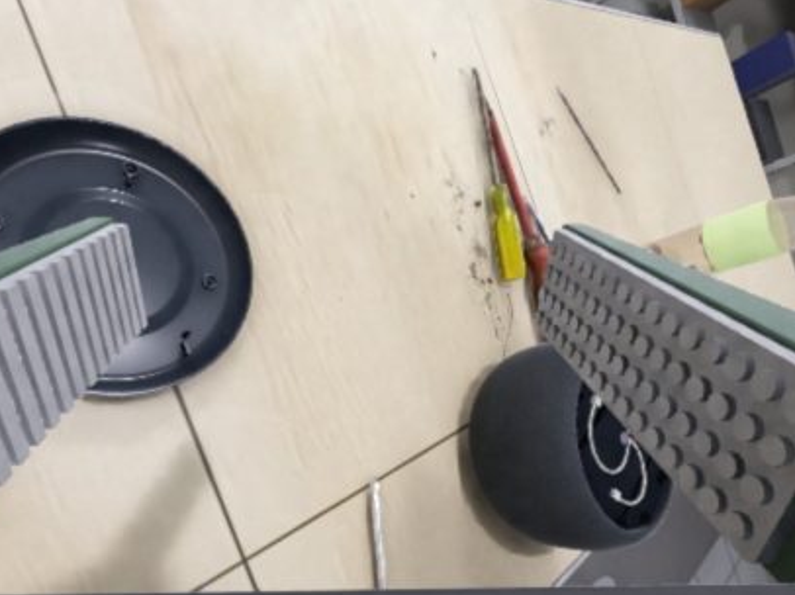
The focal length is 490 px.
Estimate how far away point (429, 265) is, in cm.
40.9
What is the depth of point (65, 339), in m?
0.08
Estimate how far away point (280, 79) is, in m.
0.35
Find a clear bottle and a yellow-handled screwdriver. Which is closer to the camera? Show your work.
Clear bottle: pixel (780, 235), depth: about 51.5 cm
Yellow-handled screwdriver: pixel (506, 233), depth: about 44.4 cm
Depths: 44.4 < 51.5
Closer to the camera: yellow-handled screwdriver
